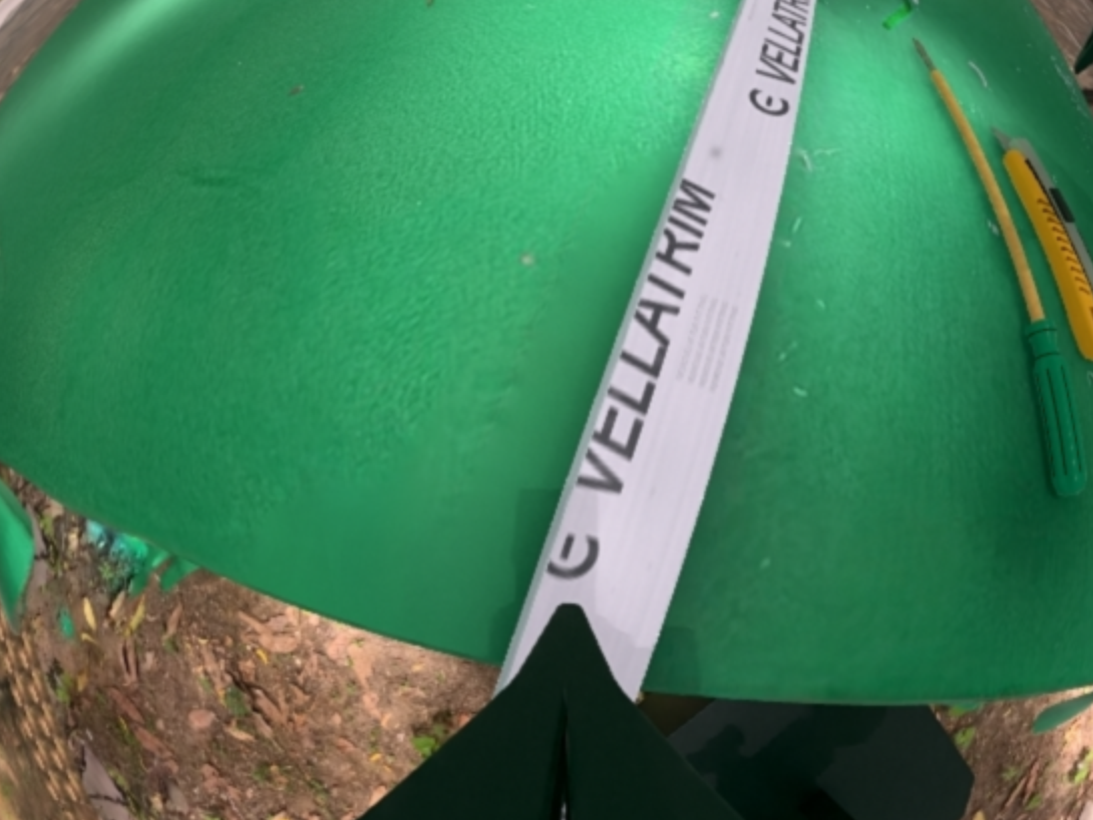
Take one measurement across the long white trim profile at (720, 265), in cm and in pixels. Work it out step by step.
Actual size ≈ 3.9 cm
Endpoints: (651, 242), (761, 279)
Apparent size = √((761 - 651)² + (279 - 242)²) = 116 px
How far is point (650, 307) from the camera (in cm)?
16.1
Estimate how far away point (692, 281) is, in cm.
16.4
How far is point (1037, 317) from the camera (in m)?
0.197
